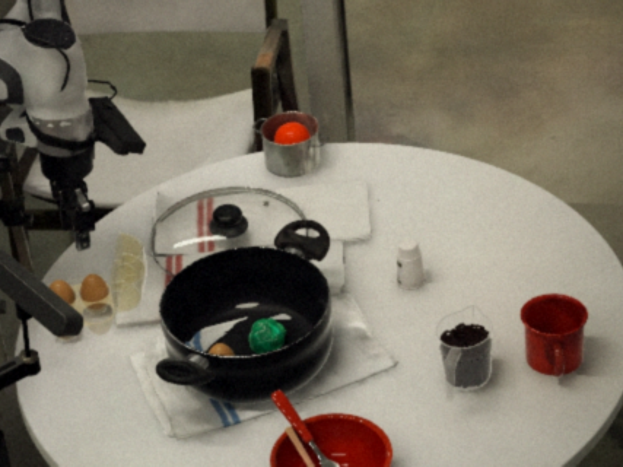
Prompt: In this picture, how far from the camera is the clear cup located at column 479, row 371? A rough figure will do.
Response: approx. 297 cm

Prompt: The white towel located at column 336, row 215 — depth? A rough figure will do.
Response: approx. 332 cm

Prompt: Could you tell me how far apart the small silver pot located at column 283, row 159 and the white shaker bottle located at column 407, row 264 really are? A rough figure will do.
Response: approx. 35 cm

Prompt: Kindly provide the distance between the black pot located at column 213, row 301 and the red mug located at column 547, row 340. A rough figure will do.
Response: approx. 51 cm

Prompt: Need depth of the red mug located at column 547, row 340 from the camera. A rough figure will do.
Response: approx. 296 cm

